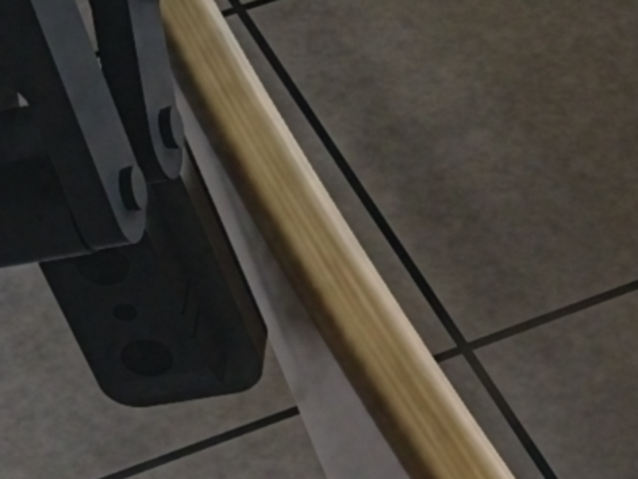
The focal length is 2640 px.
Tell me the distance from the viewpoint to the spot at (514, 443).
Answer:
135 cm.
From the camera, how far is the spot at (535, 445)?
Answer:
135 cm.
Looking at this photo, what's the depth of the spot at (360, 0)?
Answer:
159 cm.
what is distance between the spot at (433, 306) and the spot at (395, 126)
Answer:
14 cm.
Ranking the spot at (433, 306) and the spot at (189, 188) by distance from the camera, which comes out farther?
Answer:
The spot at (433, 306).
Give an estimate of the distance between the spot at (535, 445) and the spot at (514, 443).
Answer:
1 cm.
